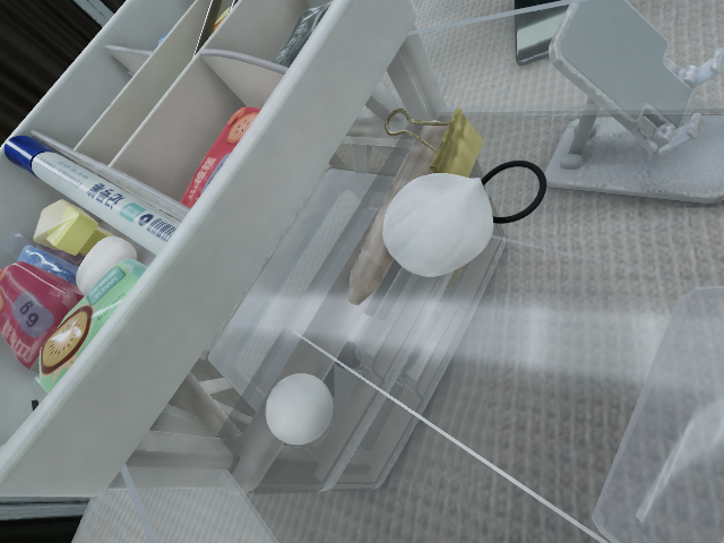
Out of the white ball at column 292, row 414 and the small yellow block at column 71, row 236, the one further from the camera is the small yellow block.
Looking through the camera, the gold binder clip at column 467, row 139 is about fifteen centimetres away.
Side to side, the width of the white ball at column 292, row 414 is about two centimetres.
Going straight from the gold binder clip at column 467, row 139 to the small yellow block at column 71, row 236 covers eighteen centimetres.
